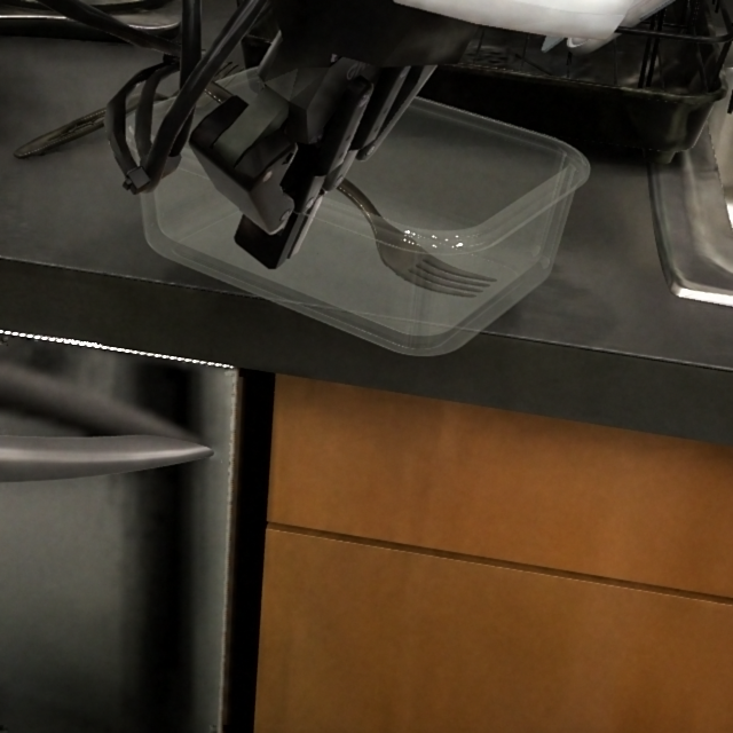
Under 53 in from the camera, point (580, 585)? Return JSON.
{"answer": true}

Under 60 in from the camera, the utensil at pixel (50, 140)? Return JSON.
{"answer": true}

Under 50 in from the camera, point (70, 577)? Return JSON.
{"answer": true}

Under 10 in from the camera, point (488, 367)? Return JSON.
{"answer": false}

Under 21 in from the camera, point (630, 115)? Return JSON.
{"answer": false}

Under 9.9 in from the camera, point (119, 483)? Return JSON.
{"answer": false}

